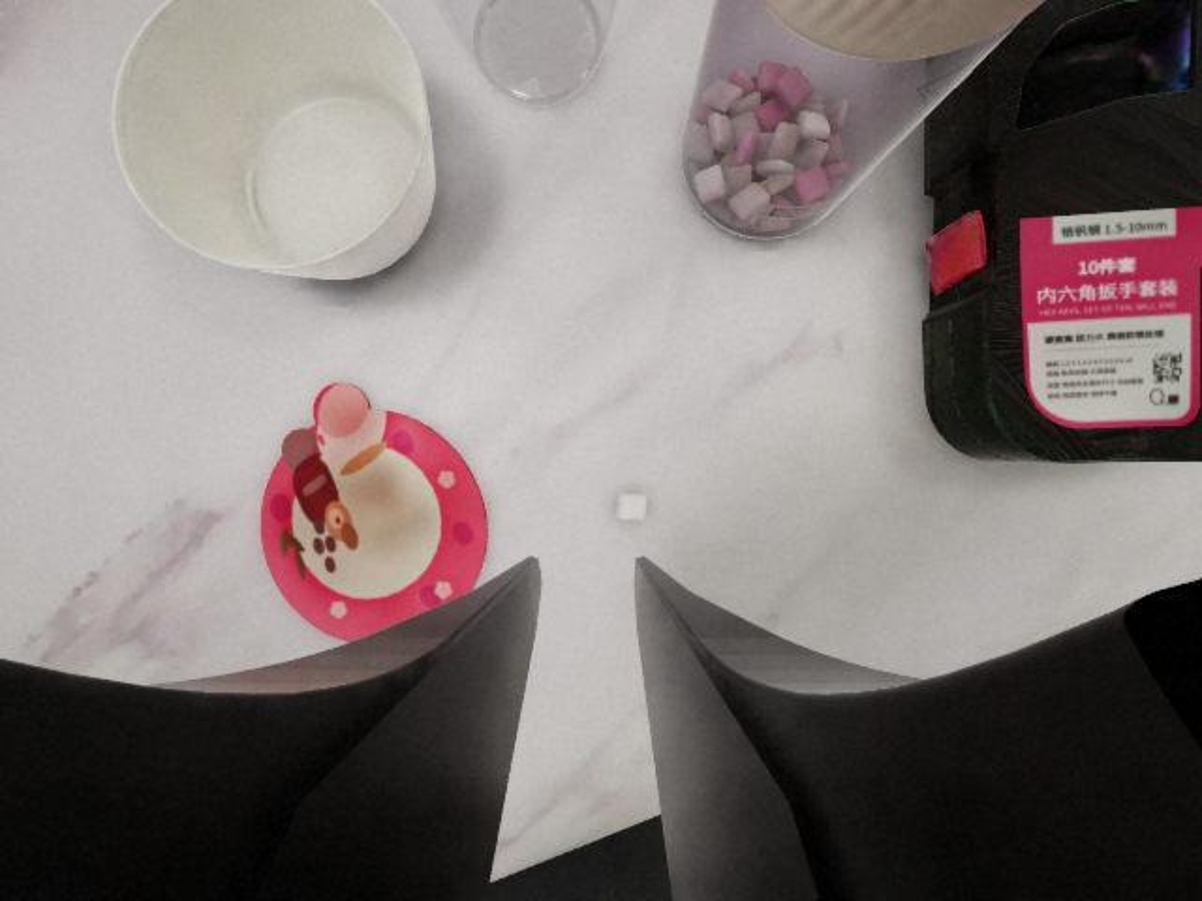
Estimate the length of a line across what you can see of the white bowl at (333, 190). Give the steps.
Real span ≈ 12.4 cm
Edges: (112, 139), (431, 139)
Span in pixels = 431 - 112 = 319 px
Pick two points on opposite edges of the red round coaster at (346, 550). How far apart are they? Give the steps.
Real span ≈ 11.4 cm
Edges: (315, 628), (426, 425)
Span in pixels = √((426 - 315)² + (628 - 425)²) = 231 px
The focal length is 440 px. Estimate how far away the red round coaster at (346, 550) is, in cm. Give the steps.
Distance = focal length × real span / span in pixels = 440 × 11.4 / 231 = 21.7 cm
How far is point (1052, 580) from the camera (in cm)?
21.8
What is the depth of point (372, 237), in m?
0.17
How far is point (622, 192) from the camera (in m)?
0.22
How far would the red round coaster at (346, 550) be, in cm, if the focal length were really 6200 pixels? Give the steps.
Distance = focal length × real span / span in pixels = 6200 × 11.4 / 231 = 306.0 cm
